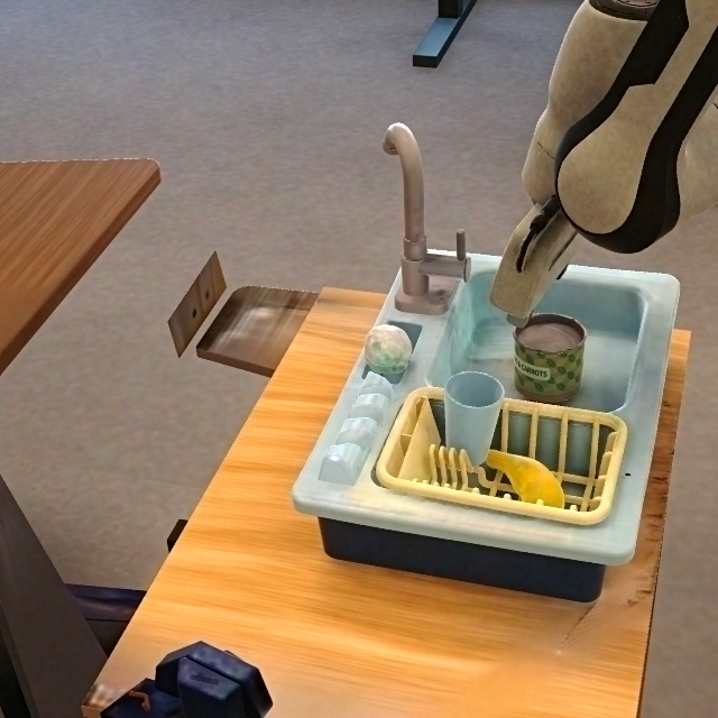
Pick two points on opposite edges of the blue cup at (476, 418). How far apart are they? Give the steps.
Physical size ≈ 4.2 cm
Endpoints: (445, 410), (495, 424)
Size in pixels = sqrt((495 - 445)^2 + (424 - 410)^2) = 52 px
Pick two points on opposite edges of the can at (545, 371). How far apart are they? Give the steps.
Physical size ≈ 6.3 cm
Endpoints: (513, 371), (583, 373)
Size in pixels = sqrt((583 - 513)^2 + (373 - 371)^2) = 70 px
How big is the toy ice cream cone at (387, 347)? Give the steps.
Physical size ≈ 4.4 cm
Endpoints: (387, 325), (387, 373)
Size in pixels = 373 - 325 = 48 px
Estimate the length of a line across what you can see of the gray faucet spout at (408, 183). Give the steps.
Physical size ≈ 12.4 cm
Endpoints: (396, 123), (423, 257)
Size in pixels = sqrt((423 - 396)^2 + (257 - 123)^2) = 137 px
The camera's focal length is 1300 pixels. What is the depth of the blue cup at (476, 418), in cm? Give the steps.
Distance from the camera = focal length * physical size / size in pixels = 1300 * 4.2 / 52 = 105.0 cm
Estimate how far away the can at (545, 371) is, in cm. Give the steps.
Distance from the camera = focal length * physical size / size in pixels = 1300 * 6.3 / 70 = 117.0 cm
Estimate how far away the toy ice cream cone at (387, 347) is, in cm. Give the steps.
Distance from the camera = focal length * physical size / size in pixels = 1300 * 4.4 / 48 = 119.2 cm
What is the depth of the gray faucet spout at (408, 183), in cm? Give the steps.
Distance from the camera = focal length * physical size / size in pixels = 1300 * 12.4 / 137 = 117.7 cm
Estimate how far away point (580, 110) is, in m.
0.990
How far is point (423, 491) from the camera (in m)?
1.000
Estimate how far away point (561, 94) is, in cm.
99.9
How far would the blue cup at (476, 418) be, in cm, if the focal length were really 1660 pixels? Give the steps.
Distance from the camera = focal length * physical size / size in pixels = 1660 * 4.2 / 52 = 134.1 cm
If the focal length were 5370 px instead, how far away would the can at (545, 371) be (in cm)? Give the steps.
Distance from the camera = focal length * physical size / size in pixels = 5370 * 6.3 / 70 = 483.3 cm
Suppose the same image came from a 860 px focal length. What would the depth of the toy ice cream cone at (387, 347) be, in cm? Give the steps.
Distance from the camera = focal length * physical size / size in pixels = 860 * 4.4 / 48 = 78.8 cm
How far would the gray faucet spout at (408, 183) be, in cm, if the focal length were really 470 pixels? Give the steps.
Distance from the camera = focal length * physical size / size in pixels = 470 * 12.4 / 137 = 42.5 cm
